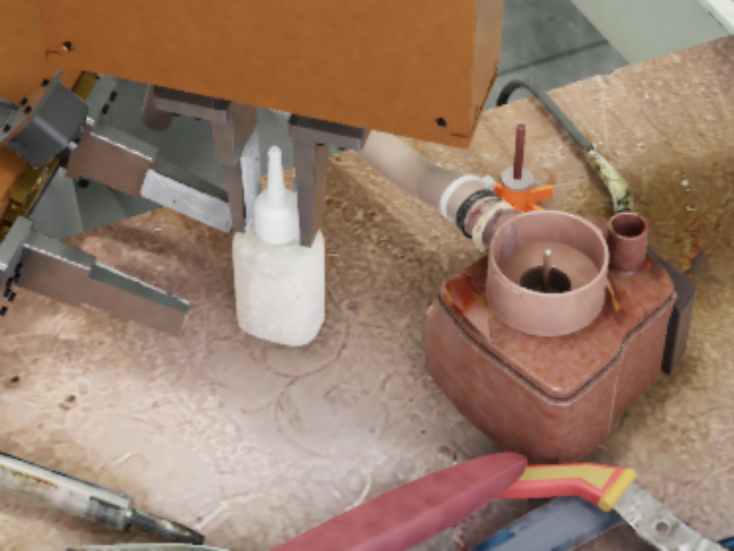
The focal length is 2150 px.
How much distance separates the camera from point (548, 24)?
Roughly 222.0 cm
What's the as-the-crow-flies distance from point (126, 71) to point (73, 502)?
Roughly 15.9 cm
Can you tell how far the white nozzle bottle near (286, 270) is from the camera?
Roughly 82.1 cm
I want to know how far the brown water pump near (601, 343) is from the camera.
Roughly 78.8 cm
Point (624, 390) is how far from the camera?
Roughly 82.4 cm
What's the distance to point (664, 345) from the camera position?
Roughly 83.3 cm
